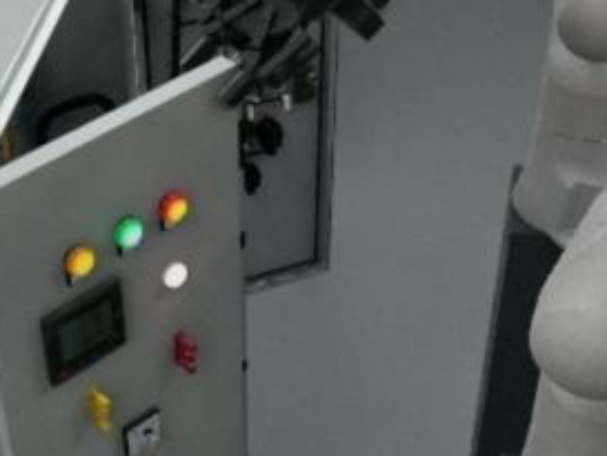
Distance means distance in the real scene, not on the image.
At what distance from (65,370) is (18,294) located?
11.9 centimetres

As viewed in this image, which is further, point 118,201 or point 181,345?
point 181,345

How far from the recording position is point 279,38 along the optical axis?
1234mm

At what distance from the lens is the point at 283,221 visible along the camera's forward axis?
2099mm

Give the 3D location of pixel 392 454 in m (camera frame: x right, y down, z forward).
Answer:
(0.199, 0.510, 2.982)

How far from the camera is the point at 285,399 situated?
309.8 cm

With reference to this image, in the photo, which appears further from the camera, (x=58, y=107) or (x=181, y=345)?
(x=58, y=107)

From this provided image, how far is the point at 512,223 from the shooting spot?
1692 millimetres

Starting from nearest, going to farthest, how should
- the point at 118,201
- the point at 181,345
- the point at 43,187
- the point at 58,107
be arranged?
the point at 43,187, the point at 118,201, the point at 181,345, the point at 58,107

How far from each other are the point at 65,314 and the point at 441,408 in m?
1.979

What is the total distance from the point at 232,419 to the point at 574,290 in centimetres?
60.6

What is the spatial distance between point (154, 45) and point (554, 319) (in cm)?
89.9

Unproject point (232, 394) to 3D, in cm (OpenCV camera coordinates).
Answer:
(-8.3, 19.3, 151.9)

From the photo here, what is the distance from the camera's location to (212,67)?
1225 millimetres

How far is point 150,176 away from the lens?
1220 millimetres

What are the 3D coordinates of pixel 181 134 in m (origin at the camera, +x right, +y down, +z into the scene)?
(-0.115, -0.088, 1.222)

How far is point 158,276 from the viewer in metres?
1.307

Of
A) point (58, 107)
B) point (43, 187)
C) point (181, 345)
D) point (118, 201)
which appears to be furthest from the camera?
point (58, 107)

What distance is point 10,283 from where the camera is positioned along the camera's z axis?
1155 millimetres

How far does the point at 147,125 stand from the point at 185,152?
0.223 feet

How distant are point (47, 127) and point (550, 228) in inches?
27.03

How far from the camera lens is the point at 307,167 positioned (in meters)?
2.049
